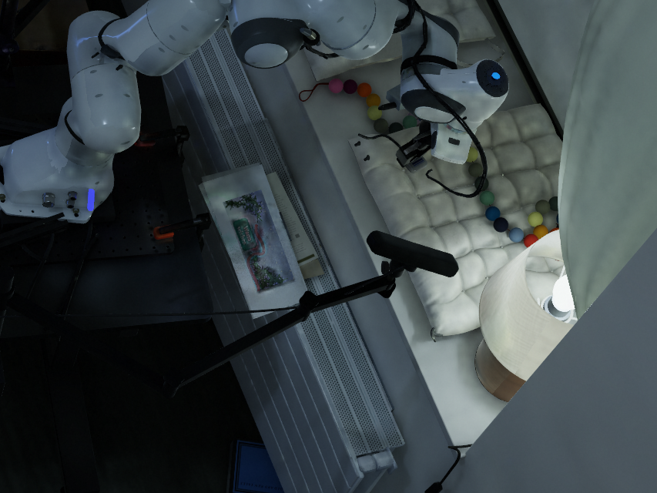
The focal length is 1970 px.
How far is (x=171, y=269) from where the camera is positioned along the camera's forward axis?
3.587m

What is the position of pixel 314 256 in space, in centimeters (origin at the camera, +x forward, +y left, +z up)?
(385.4, 2.7, -2.0)

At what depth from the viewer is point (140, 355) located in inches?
170.05

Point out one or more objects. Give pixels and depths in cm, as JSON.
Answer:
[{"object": "colourful ball garland", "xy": [484, 198], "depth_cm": 373.7}, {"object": "beige book", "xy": [310, 265], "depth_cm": 386.1}]

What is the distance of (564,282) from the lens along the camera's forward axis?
3398 millimetres

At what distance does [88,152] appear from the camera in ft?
11.142

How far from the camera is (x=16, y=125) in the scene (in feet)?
11.825

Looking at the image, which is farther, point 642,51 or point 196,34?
point 196,34

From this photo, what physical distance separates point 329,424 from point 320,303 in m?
0.578

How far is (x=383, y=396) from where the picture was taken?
3806mm

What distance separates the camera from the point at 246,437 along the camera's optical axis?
429.2 cm

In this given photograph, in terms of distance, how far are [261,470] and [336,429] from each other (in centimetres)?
51.3

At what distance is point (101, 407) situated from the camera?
4.239m

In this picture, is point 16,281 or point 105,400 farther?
point 105,400

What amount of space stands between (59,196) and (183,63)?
0.639 metres

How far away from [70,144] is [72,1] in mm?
1185

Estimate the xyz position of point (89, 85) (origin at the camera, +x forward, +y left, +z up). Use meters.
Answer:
(3.242, 0.393, 0.265)

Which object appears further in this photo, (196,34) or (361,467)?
(361,467)
